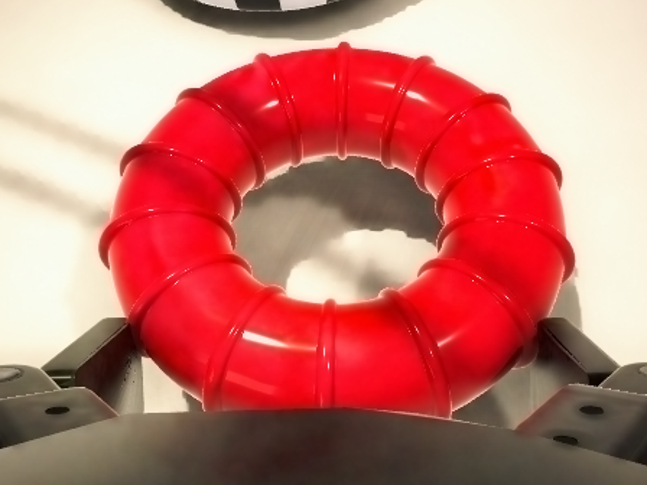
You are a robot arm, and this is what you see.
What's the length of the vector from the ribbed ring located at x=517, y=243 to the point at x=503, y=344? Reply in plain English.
0.019 m or so.
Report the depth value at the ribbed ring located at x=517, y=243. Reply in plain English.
0.146 m from the camera.
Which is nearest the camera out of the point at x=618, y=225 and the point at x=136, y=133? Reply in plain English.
The point at x=618, y=225 is nearer the lens.
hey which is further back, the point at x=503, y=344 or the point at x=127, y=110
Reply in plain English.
The point at x=127, y=110 lies farther out.
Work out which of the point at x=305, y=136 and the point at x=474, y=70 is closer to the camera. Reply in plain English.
Going with the point at x=305, y=136.
